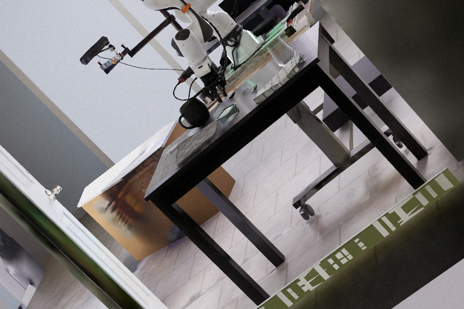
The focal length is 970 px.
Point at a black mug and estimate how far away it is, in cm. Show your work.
Position in the image: (194, 111)
Edge pixels: (181, 126), (203, 103)
Span in the image = sqrt((203 - 181)^2 + (126 - 103)^2) = 32 px
Actual span ≈ 13.5 cm
Distance from the camera = focal length * actual span / span in the image = 970 * 13.5 / 32 = 409.2 cm
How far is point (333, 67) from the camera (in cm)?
541.2
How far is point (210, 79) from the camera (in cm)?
404.6
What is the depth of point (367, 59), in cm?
517.0
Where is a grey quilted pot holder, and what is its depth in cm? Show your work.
Position in the image: (187, 151)
Edge pixels: (176, 157), (216, 124)
Span in the image = sqrt((216 - 176)^2 + (157 - 124)^2) = 52 px
Actual span ≈ 21.3 cm
Distance from the camera = focal length * actual span / span in the image = 970 * 21.3 / 52 = 397.3 cm
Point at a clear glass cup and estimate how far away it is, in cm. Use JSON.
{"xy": [279, 45], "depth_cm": 375.2}
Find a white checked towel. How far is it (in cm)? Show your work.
Position in the image: (287, 74)
Edge pixels: (255, 103), (304, 55)
Span in the image = sqrt((304 - 255)^2 + (103 - 55)^2) = 69 px
Actual span ≈ 25.7 cm
Distance from the camera = focal length * actual span / span in the image = 970 * 25.7 / 69 = 361.3 cm
